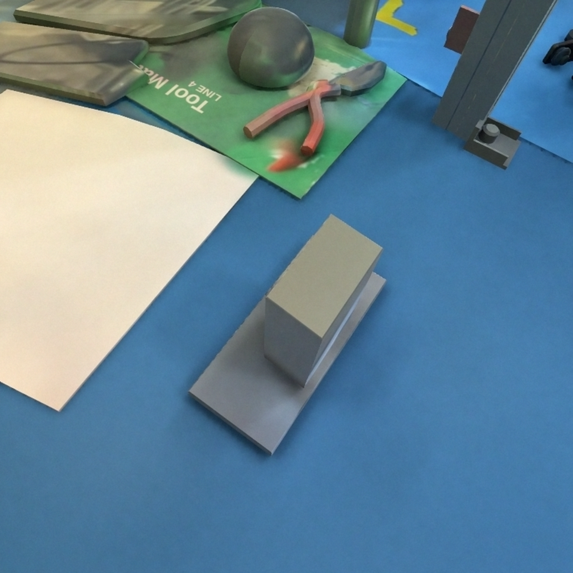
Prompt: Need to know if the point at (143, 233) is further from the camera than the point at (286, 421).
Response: yes

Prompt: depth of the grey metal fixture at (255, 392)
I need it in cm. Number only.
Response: 26.7

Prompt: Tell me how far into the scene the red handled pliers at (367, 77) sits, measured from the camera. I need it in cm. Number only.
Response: 40.2

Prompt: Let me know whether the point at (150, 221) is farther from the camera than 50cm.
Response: no

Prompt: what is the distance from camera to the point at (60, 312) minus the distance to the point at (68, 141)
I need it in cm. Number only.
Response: -6.7

